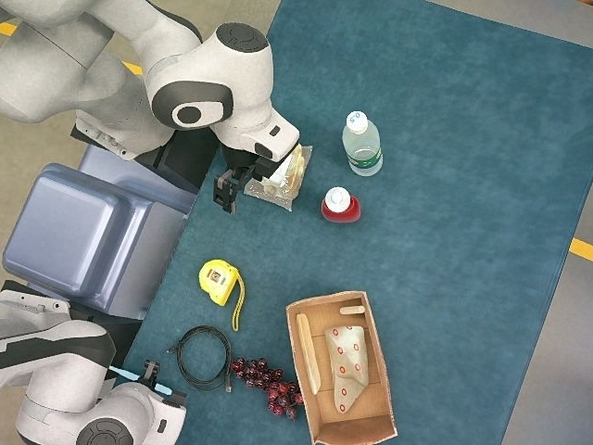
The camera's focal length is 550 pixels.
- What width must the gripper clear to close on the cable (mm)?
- 110 mm
